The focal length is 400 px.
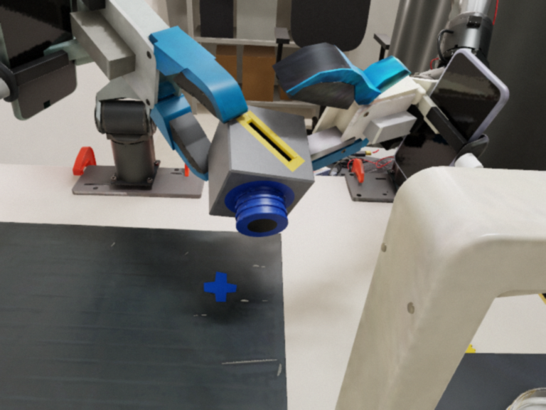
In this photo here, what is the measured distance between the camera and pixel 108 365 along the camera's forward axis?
0.316 m

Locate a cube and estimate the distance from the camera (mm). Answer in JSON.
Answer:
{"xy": [266, 153], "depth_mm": 314}

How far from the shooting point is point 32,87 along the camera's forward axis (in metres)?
0.373

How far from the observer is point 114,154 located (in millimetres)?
755

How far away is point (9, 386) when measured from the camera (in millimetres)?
298

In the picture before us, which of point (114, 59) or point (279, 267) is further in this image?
point (279, 267)

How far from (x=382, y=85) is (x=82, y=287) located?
13.14 inches

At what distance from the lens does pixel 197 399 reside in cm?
29.7

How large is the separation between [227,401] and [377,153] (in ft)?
3.150

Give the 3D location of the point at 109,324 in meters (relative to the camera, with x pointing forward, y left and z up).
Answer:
(0.347, 0.141, -0.103)

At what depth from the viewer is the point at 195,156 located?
1.234ft

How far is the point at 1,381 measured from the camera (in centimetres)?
30.1

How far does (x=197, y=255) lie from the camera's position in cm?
42.3

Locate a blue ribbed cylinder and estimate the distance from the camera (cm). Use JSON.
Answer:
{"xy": [266, 211], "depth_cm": 30.4}

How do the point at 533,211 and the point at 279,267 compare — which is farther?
the point at 279,267

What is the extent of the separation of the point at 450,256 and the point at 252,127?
0.764 ft

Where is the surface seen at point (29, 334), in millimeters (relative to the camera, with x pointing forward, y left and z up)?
(334, 202, -108)

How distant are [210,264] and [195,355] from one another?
10.6cm

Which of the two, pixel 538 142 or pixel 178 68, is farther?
pixel 538 142
